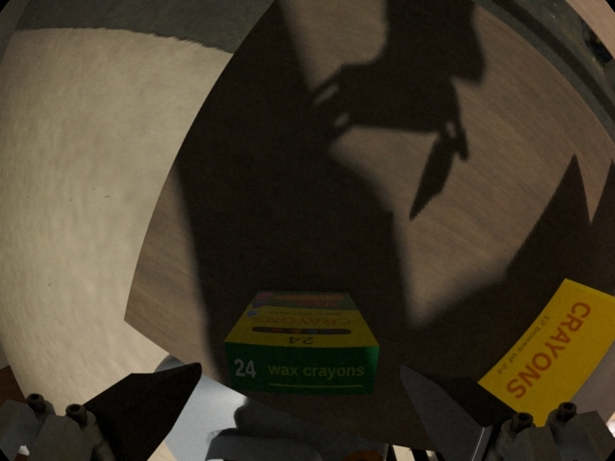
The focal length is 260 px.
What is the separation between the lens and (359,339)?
10.9 cm

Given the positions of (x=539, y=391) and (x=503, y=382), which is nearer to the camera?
(x=539, y=391)

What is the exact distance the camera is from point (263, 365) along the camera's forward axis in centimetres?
10.5

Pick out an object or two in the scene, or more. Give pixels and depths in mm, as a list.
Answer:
- crayon pack (276, 330): 120 mm

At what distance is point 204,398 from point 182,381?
1.381 ft

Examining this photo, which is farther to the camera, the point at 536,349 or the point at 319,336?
the point at 536,349

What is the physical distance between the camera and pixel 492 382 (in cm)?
17.7

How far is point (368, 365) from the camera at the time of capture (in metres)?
0.103

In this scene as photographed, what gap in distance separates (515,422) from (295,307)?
136mm

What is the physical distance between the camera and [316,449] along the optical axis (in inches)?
14.47

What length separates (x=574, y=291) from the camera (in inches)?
6.25

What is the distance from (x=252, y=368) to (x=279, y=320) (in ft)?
0.110

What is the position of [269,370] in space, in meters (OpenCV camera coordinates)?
(-0.017, 0.063, 0.105)

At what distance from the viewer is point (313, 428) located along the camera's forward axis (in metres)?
0.373

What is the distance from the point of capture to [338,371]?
104 millimetres

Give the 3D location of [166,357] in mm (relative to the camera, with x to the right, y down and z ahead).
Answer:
(-299, 272, 451)

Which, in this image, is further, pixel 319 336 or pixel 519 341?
pixel 519 341

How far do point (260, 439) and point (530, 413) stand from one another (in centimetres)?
43.5
